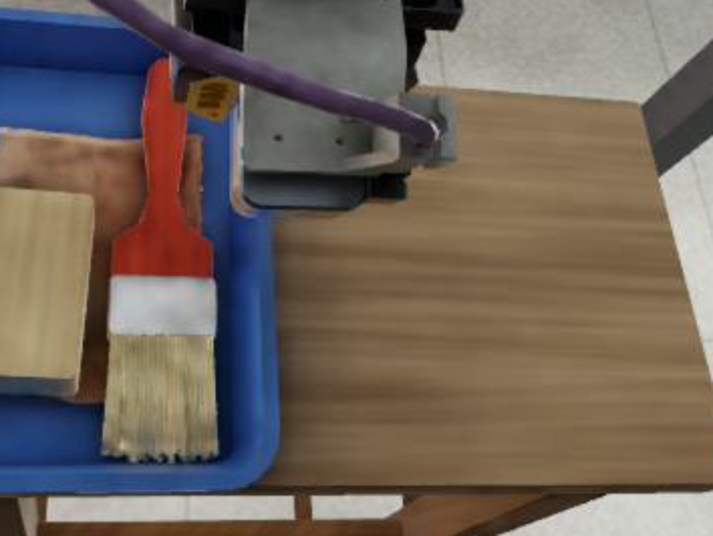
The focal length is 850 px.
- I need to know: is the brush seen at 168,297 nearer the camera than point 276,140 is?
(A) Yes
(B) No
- (B) No
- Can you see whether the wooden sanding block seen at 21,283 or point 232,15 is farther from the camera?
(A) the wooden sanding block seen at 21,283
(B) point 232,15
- (A) the wooden sanding block seen at 21,283
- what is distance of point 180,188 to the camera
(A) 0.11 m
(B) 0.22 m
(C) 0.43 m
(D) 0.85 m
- (C) 0.43 m
